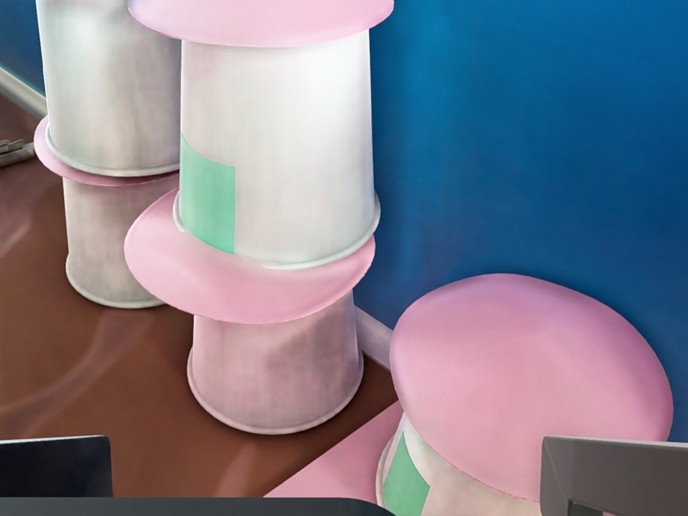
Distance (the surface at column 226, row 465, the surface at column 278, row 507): 204 mm
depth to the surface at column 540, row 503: 122 mm
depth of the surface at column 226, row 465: 236 mm
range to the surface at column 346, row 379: 254 mm
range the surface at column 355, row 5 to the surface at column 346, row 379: 138 mm
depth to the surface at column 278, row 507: 43 mm
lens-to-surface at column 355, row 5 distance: 173 mm
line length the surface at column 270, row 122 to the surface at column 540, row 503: 114 mm
